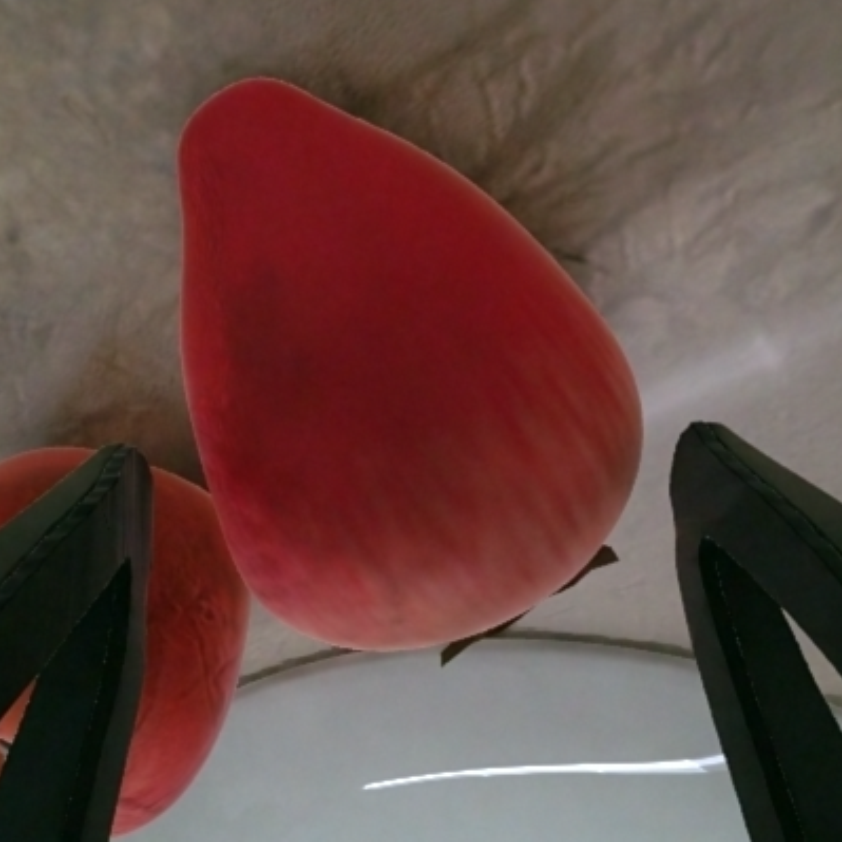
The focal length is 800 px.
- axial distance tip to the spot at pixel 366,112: 4.5 centimetres
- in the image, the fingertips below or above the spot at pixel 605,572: above
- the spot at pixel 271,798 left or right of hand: left
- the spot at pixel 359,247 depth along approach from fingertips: 0.9 centimetres
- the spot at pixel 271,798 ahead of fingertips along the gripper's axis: 1.9 centimetres
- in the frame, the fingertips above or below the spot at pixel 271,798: above
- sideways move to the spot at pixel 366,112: left by 0.6 centimetres
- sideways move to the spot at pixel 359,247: left by 0.7 centimetres
